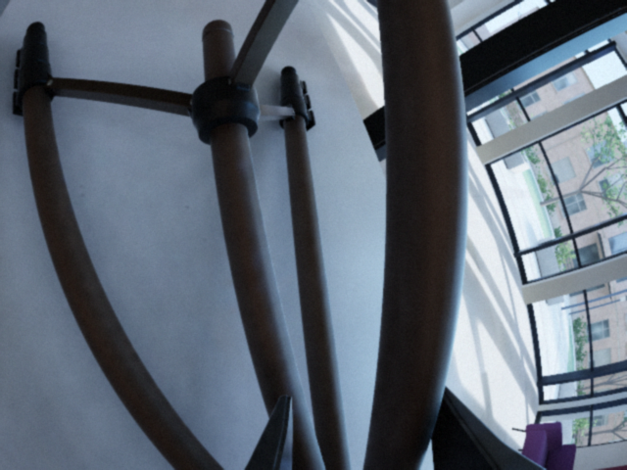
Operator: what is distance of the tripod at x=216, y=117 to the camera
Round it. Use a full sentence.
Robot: The estimated depth of the tripod at x=216, y=117 from the camera is 11 cm.
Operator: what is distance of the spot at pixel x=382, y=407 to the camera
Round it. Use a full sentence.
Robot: The estimated depth of the spot at pixel x=382, y=407 from the camera is 6 cm.
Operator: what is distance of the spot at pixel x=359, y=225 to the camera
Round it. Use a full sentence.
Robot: The estimated depth of the spot at pixel x=359, y=225 from the camera is 28 cm.
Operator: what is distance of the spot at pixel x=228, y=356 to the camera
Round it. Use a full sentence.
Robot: The estimated depth of the spot at pixel x=228, y=356 from the camera is 17 cm.
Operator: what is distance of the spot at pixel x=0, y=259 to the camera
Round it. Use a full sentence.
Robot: The estimated depth of the spot at pixel x=0, y=259 from the camera is 9 cm.
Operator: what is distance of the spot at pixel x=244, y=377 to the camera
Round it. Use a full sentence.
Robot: The estimated depth of the spot at pixel x=244, y=377 from the camera is 17 cm.
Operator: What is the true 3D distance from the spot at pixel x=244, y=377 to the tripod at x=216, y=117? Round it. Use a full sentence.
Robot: In the real scene, the spot at pixel x=244, y=377 and the tripod at x=216, y=117 are separated by 15 cm, point to point.
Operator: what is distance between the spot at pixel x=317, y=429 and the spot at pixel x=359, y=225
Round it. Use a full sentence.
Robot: The distance separating the spot at pixel x=317, y=429 and the spot at pixel x=359, y=225 is roughly 19 cm.
